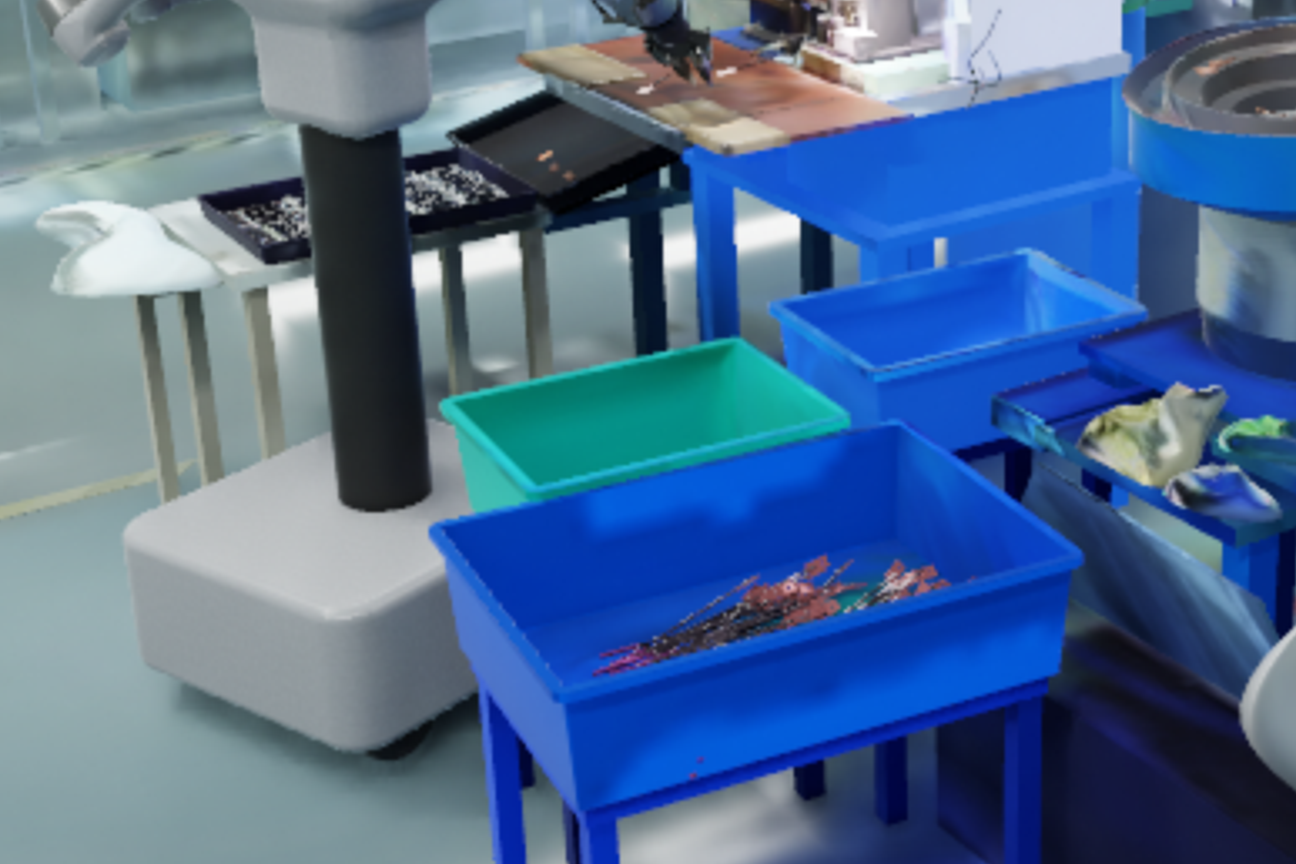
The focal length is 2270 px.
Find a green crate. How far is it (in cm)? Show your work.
Pixel: (520, 460)
Opposite edges: (462, 455), (806, 382)
Size in the image = √((806 − 462)² + (455 − 382)²) = 352 px
Physical size ≈ 42.9 cm
Depth = focal length × physical size / size in the image = 2270 × 42.9 / 352 = 276.7 cm
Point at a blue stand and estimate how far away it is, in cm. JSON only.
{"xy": [507, 835], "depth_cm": 259.6}
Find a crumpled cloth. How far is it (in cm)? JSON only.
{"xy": [1274, 443], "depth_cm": 258.3}
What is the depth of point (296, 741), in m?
3.06
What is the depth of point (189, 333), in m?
3.68
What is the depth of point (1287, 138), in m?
2.59
